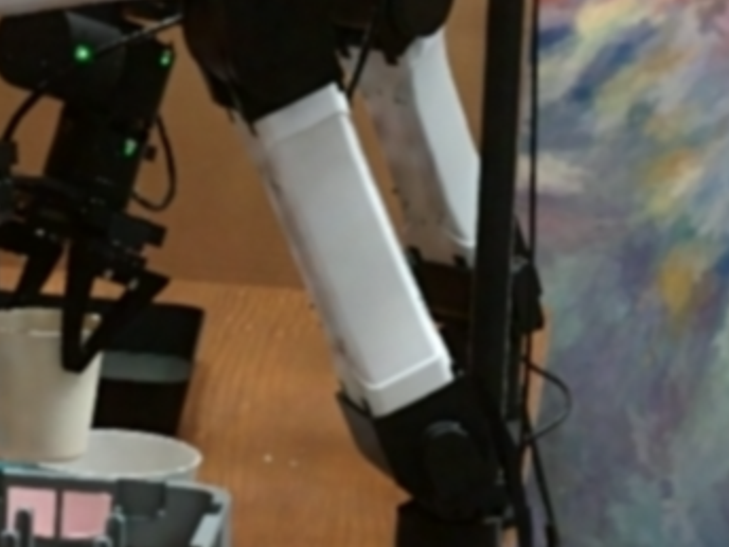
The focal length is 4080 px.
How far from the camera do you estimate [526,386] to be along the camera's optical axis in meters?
2.696

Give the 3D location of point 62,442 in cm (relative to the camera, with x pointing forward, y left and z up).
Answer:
(248.3, 18.3, -10.2)

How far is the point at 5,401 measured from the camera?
247.7 centimetres

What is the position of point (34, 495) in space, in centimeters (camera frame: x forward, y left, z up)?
(257.3, 20.7, -13.9)

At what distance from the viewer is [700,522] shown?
349.6cm

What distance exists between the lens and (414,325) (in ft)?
7.749

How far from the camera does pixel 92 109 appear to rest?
2487 millimetres

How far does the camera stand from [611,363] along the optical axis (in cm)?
347.3

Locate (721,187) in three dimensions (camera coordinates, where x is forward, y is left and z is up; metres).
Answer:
(3.437, -0.301, 0.072)

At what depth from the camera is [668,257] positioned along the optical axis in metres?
3.452

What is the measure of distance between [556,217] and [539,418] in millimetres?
176

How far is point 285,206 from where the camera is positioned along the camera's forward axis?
2334 millimetres

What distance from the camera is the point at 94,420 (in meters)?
2.919
